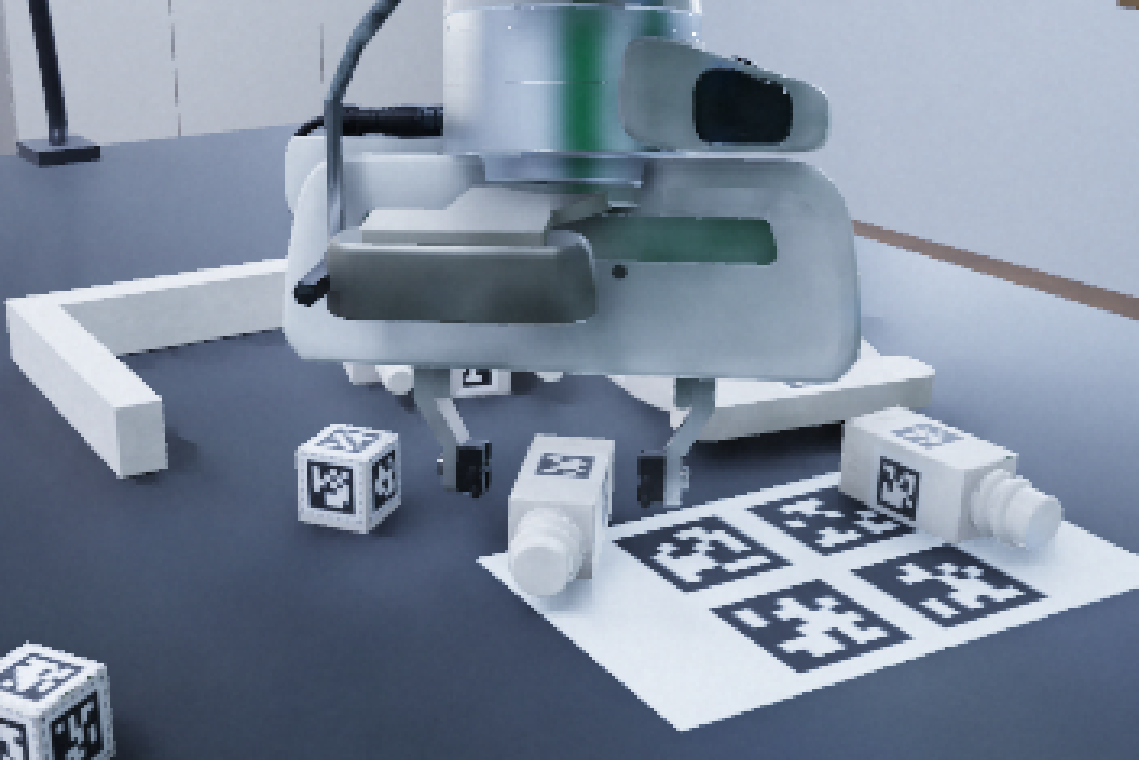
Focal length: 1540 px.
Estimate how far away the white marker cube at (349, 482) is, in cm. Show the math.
Physical size ≈ 4.0 cm
Opposite edges: (349, 426), (349, 529)
Apparent size = 529 − 426 = 103 px
Distance from the camera = focal length × physical size ÷ apparent size = 1540 × 4.0 ÷ 103 = 59.8 cm
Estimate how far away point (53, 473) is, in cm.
63.7
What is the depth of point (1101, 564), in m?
0.550
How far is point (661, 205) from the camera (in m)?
0.513
